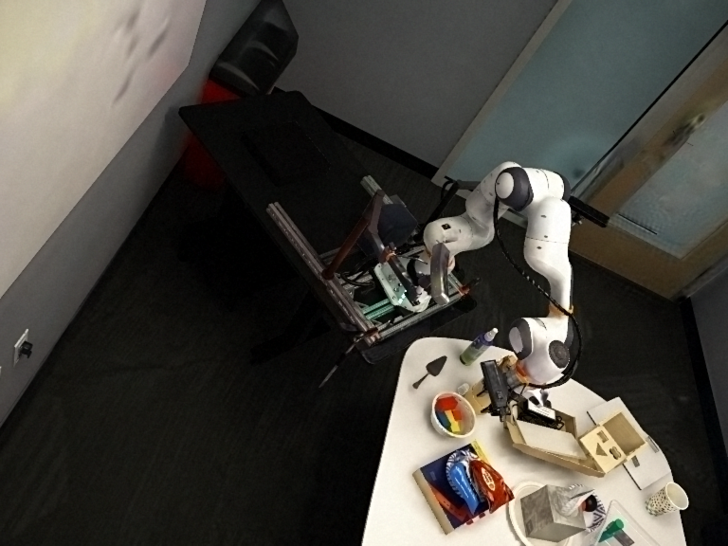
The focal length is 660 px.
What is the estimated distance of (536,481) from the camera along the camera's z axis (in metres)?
2.07

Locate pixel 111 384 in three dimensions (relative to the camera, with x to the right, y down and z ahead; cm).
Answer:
(-95.8, 42.2, 250.7)

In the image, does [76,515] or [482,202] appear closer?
[482,202]

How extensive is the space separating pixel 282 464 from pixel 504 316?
5.402 feet

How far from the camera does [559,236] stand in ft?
5.50

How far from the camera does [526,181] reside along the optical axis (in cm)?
170.0

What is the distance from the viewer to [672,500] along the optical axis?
218.1 centimetres

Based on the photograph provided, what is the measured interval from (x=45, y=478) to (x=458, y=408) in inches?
54.93

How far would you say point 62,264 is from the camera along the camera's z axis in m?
2.03

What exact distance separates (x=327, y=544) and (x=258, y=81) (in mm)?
1988

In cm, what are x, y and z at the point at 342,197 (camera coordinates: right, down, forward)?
(-8.1, -28.5, 250.1)

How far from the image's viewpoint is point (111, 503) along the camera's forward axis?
7.382ft

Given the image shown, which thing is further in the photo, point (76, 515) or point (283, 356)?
point (283, 356)

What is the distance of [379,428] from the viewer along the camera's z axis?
2.89 meters

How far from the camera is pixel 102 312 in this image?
2.68 meters

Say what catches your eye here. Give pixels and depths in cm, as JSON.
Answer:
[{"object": "red snack bag", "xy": [490, 480], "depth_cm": 182.8}, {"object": "blue snack bag", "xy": [460, 473], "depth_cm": 179.9}, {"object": "white flat board", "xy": [648, 462], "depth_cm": 232.7}, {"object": "wooden shape sorter cube", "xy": [602, 436], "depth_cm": 214.5}, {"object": "grey tissue box", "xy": [542, 507], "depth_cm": 189.6}, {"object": "patterned paper cup", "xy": [675, 500], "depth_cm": 217.3}]

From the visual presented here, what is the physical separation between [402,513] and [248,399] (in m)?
1.08

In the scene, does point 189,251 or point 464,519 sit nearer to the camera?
point 464,519
